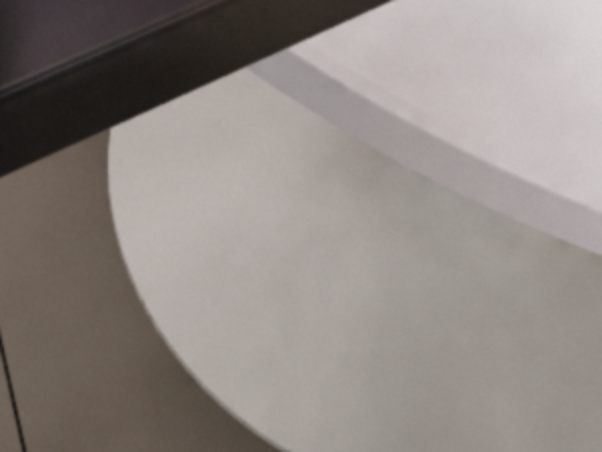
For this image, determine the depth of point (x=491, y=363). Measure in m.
1.34 m
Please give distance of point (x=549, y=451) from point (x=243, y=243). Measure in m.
0.27 m
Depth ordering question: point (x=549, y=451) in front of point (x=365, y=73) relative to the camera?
No
